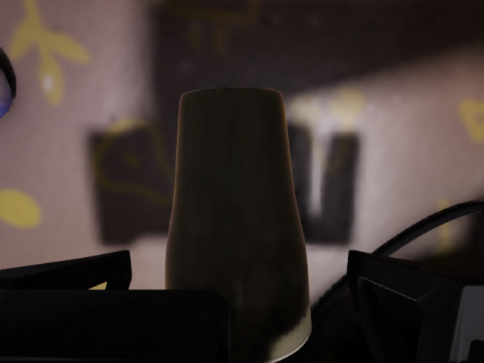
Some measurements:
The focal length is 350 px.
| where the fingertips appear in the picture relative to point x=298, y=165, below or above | below |
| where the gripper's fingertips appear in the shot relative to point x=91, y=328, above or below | above |
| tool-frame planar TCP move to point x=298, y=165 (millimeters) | right 34; up 34 |
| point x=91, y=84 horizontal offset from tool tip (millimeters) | left 81 |
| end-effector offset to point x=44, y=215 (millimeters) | left 118; up 3; forward 52 |
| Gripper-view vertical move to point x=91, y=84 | up |
